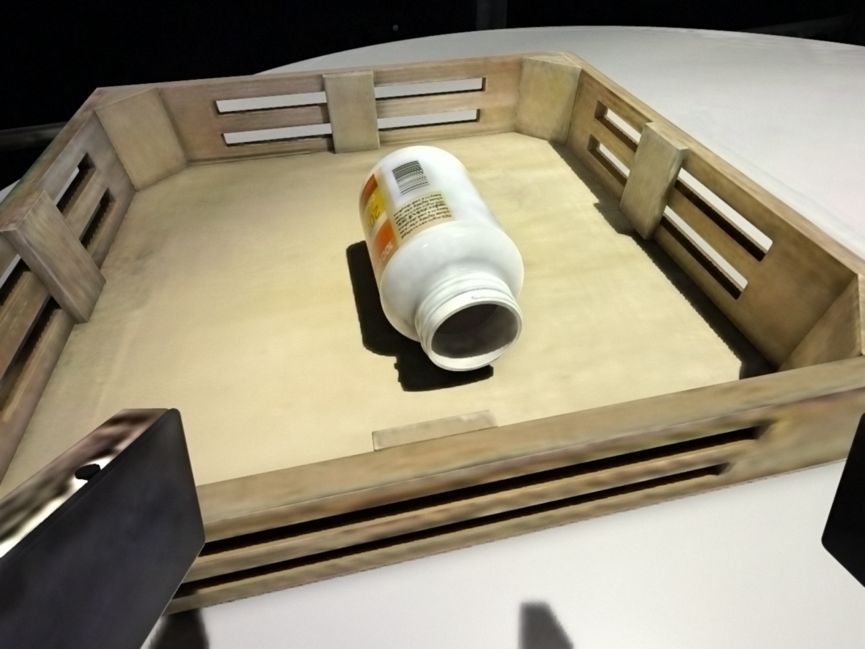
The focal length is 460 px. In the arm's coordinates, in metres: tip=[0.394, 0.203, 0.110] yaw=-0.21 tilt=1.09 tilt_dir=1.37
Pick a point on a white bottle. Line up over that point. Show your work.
White bottle: at (443, 244)
Going straight down, the gripper lands at: (473, 585)
Gap right in the image ≈ -0.008 m
Gap up in the image ≈ 0.088 m
Image right, in the arm's axes = (cos(yaw), sin(yaw)) = (cos(-0.21), sin(-0.21)) = (0.978, -0.208)
Image up, in the arm's axes = (-sin(yaw), cos(yaw)) = (0.208, 0.978)
Move = gap right · image right + gap up · image up = -0.008 · (0.978, -0.208) + 0.088 · (0.208, 0.978) = (0.010, 0.088) m
Goal = tip + move = (0.394, 0.203) + (0.010, 0.088) = (0.404, 0.291) m
Length of the move = √(0.010² + 0.088²) = 0.089 m
Lined up to begin with (within 0.02 m)? 0.089 ≥ 0.02, so no
